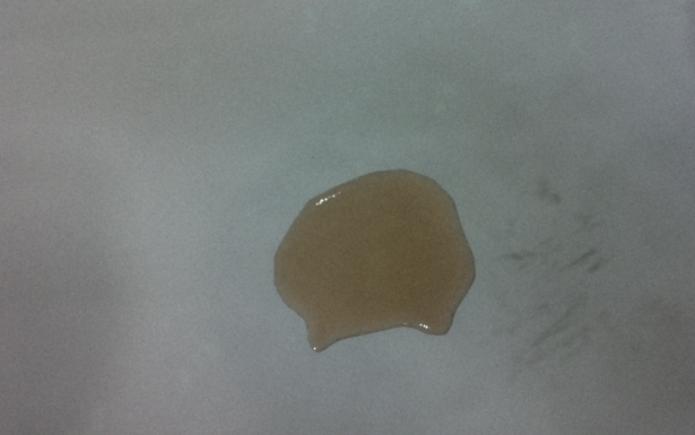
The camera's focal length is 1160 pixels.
As far as I can tell, the spot at pixel 310,223 is four hundred sixteen millimetres from the camera.
The z-distance from the camera to the spot at pixel 314,273 is four hundred four millimetres.
A straight line from the spot at pixel 318,347 to the spot at pixel 413,225 would be fifty-six millimetres long.
As far as I can tell, the spot at pixel 394,313 is three hundred eighty-nine millimetres from the camera.
The spot at pixel 310,223 lies at a distance from the spot at pixel 394,313 of about fifty millimetres.
